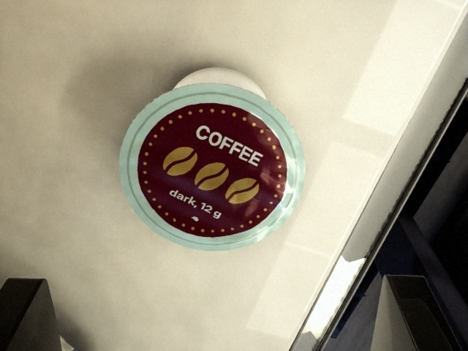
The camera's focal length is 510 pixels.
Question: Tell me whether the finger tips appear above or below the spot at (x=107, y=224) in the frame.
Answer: below

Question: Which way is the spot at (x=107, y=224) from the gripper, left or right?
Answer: left

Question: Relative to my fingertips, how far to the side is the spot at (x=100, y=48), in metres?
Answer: left by 0.041

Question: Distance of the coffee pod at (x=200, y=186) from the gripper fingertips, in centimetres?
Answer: 4.1

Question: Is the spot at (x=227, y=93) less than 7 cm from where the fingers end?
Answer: yep

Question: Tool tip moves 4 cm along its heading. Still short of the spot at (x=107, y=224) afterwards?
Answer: yep

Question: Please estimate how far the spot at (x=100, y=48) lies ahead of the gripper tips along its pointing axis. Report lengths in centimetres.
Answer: 8.6

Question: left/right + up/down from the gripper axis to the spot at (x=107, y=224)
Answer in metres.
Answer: left by 0.046 / down by 0.035

